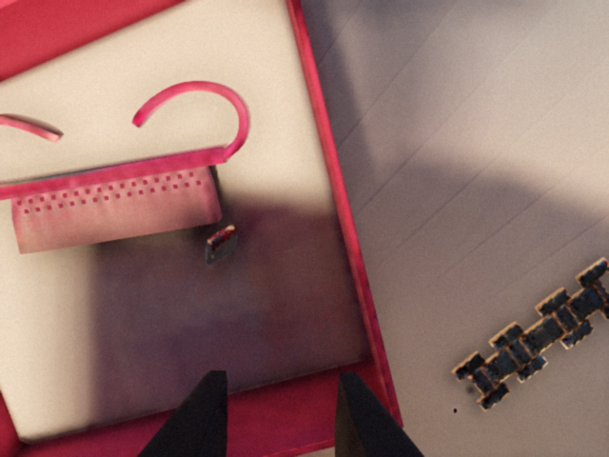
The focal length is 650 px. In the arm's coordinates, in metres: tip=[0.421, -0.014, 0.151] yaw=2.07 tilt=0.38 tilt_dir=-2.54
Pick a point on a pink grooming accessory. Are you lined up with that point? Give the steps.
Pink grooming accessory: at (72, 221)
Spot straight below the gripper: (290, 321)
Gap right in the picture ≈ -0.051 m
Gap up in the picture ≈ 0.024 m
Picture right, in the arm's axes = (cos(yaw), sin(yaw)) = (cos(2.07), sin(2.07)) = (-0.479, 0.878)
Picture up, in the arm's axes = (-sin(yaw), cos(yaw)) = (-0.878, -0.479)
Move = gap right * picture right + gap up * picture up = -0.051 * (-0.479, 0.878) + 0.024 * (-0.878, -0.479) = (0.003, -0.056) m
Goal = tip + move = (0.421, -0.014) + (0.003, -0.056) = (0.424, -0.070) m
Distance to move = sqrt(0.003^2 + (-0.056)^2) = 0.056 m
Lined up (within 0.02 m)? 0.056 >= 0.02, so no
